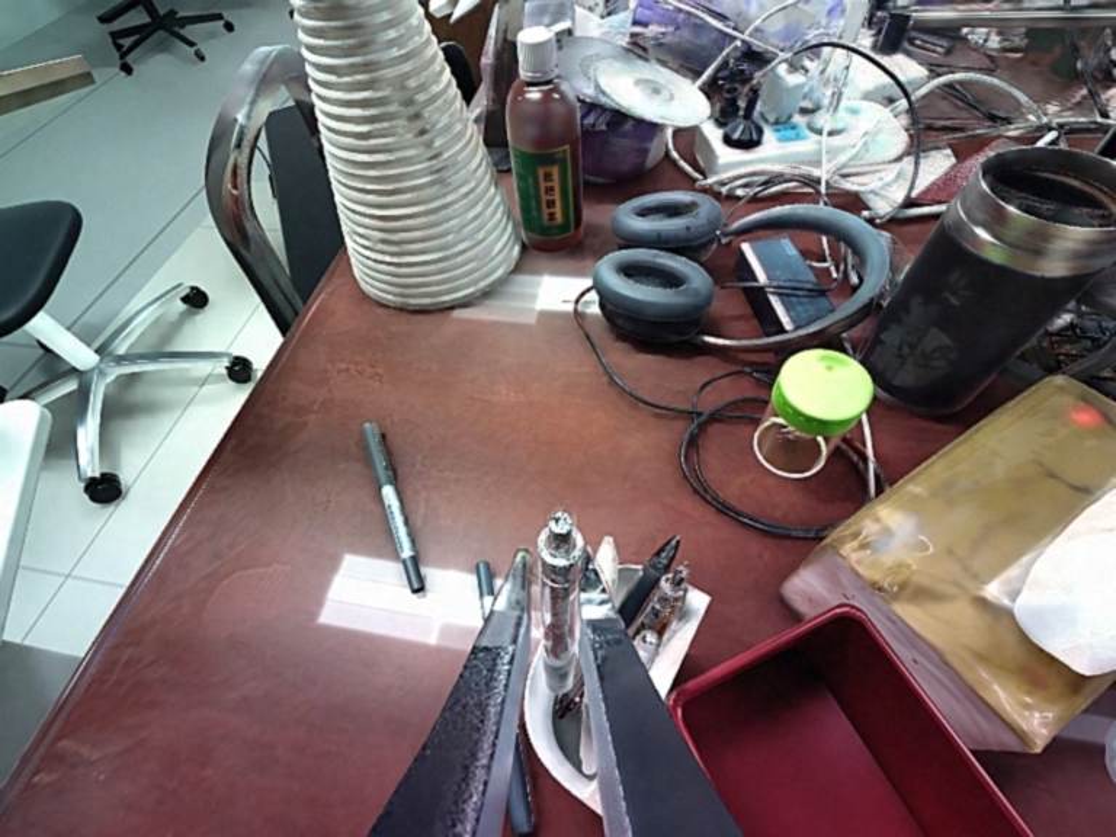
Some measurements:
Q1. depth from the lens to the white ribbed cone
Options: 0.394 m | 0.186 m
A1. 0.394 m

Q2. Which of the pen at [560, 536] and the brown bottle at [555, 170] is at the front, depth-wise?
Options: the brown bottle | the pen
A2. the pen

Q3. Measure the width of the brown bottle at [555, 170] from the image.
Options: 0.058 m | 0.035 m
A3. 0.058 m

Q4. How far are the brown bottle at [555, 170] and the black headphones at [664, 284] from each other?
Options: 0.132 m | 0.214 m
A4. 0.132 m

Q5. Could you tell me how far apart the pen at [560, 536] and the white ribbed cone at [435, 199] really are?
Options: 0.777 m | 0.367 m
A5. 0.367 m

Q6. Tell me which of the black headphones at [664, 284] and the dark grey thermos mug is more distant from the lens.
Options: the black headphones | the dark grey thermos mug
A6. the black headphones

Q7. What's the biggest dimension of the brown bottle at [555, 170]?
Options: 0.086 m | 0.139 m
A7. 0.139 m

